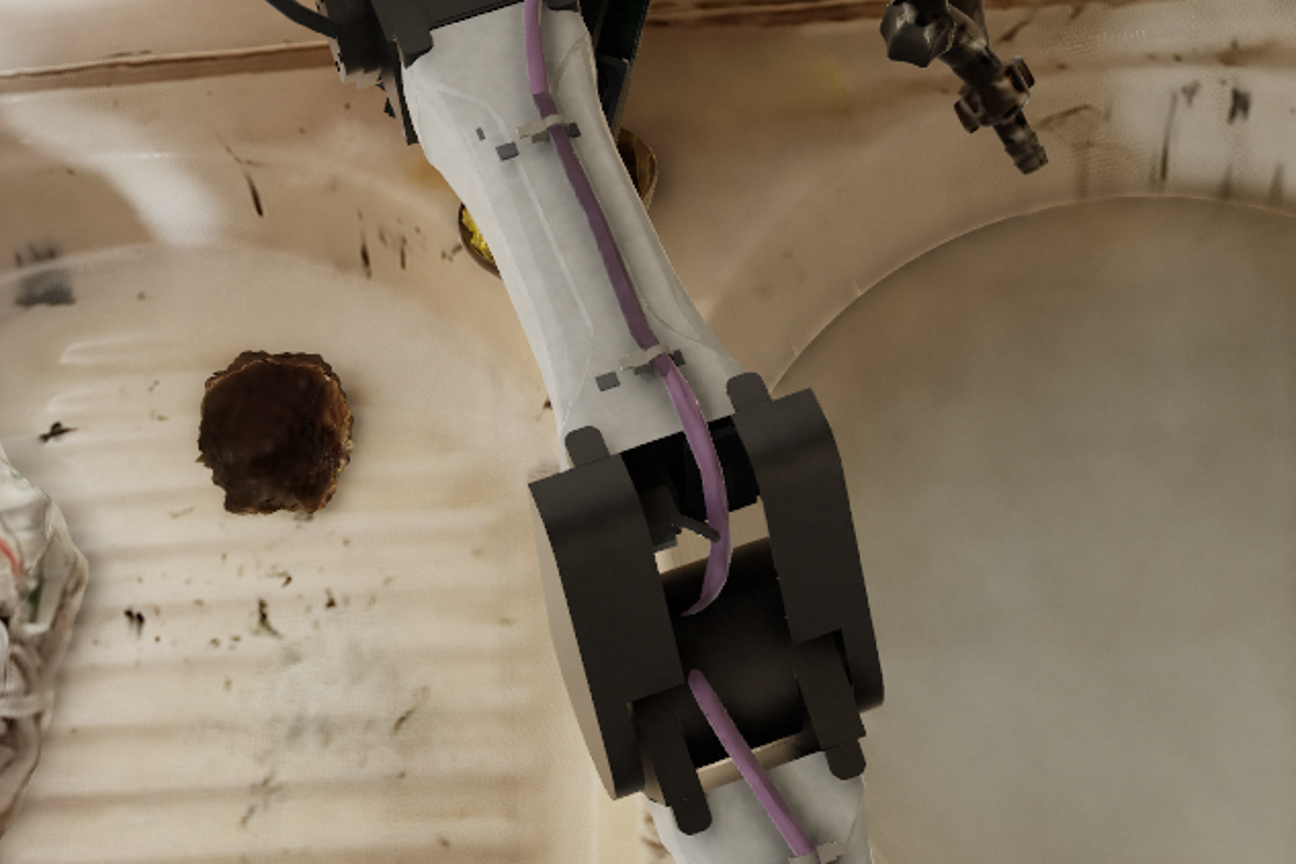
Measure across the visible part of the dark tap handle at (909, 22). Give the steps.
Real size ≈ 2.7 cm
Opposite edges: (884, 16), (953, 34)
Apparent size = √((953 − 884)² + (34 − 16)²) = 71 px
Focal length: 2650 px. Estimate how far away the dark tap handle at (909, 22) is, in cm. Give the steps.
Depth = focal length × real size ÷ apparent size = 2650 × 2.7 ÷ 71 = 100.8 cm
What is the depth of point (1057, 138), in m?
1.28
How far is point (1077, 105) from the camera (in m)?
1.27
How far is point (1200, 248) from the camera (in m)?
1.28
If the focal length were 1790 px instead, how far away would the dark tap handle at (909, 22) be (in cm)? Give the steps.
Depth = focal length × real size ÷ apparent size = 1790 × 2.7 ÷ 71 = 68.1 cm
